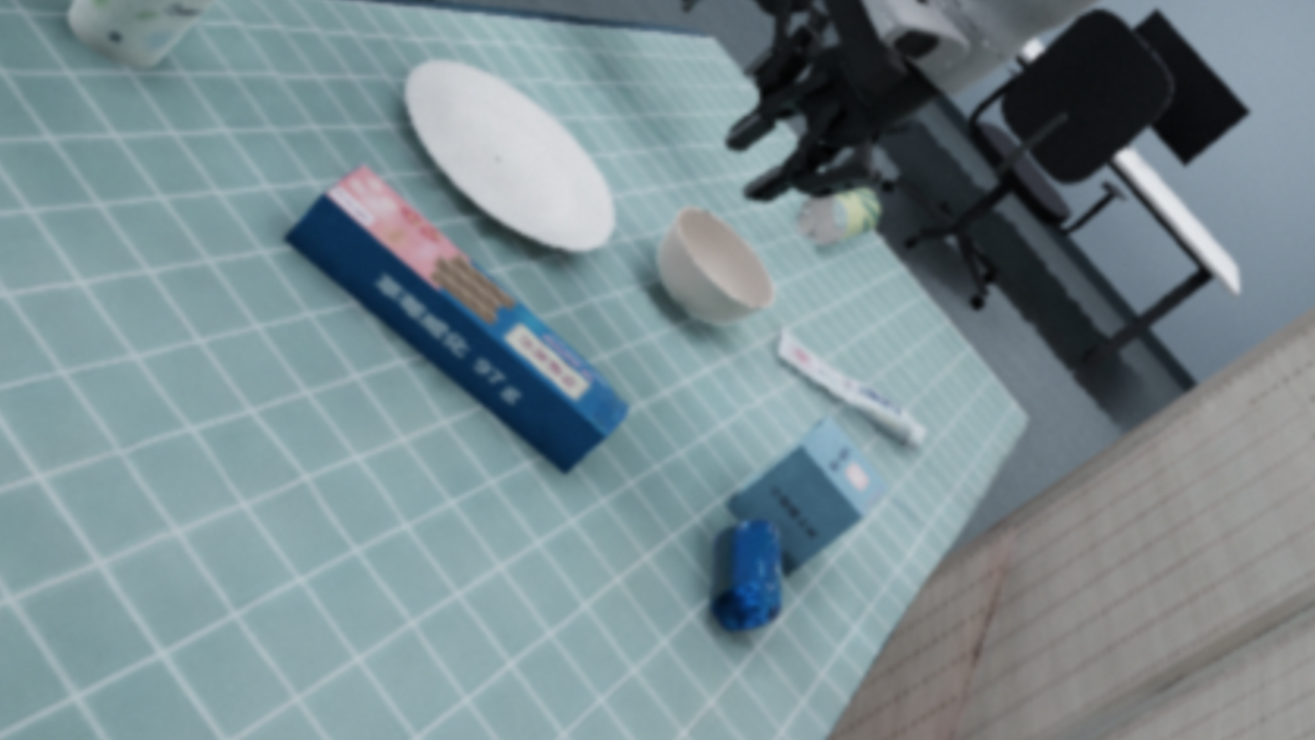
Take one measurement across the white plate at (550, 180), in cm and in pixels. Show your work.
Actual span ≈ 20.5 cm
Opposite edges: (419, 66), (599, 245)
Span in pixels = sqrt((599 - 419)^2 + (245 - 66)^2) = 254 px
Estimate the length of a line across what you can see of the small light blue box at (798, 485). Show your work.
Actual span ≈ 7.5 cm
Opposite edges: (775, 456), (838, 535)
Span in pixels = sqrt((838 - 775)^2 + (535 - 456)^2) = 101 px
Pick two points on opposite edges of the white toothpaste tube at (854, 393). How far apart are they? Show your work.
Actual span ≈ 16.9 cm
Opposite edges: (778, 336), (910, 435)
Span in pixels = sqrt((910 - 778)^2 + (435 - 336)^2) = 165 px
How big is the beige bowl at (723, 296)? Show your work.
Actual span ≈ 10.5 cm
Opposite edges: (667, 229), (752, 314)
Span in pixels = sqrt((752 - 667)^2 + (314 - 229)^2) = 120 px
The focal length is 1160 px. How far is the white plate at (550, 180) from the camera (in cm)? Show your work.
Depth = focal length * actual span / span in pixels = 1160 * 20.5 / 254 = 93.6 cm
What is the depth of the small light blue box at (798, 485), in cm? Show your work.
Depth = focal length * actual span / span in pixels = 1160 * 7.5 / 101 = 86.1 cm
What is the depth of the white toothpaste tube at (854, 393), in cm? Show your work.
Depth = focal length * actual span / span in pixels = 1160 * 16.9 / 165 = 118.8 cm
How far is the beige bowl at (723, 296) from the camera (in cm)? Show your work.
Depth = focal length * actual span / span in pixels = 1160 * 10.5 / 120 = 101.5 cm
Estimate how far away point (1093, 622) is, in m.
1.412
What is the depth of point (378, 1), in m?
1.007
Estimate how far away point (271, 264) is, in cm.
69.2
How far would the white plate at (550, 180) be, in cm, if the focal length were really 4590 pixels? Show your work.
Depth = focal length * actual span / span in pixels = 4590 * 20.5 / 254 = 370.5 cm
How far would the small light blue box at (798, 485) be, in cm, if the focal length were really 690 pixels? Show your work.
Depth = focal length * actual span / span in pixels = 690 * 7.5 / 101 = 51.2 cm
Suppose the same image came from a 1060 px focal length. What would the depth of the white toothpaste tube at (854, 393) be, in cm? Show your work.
Depth = focal length * actual span / span in pixels = 1060 * 16.9 / 165 = 108.6 cm
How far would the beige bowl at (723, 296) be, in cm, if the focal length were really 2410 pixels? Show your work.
Depth = focal length * actual span / span in pixels = 2410 * 10.5 / 120 = 210.9 cm
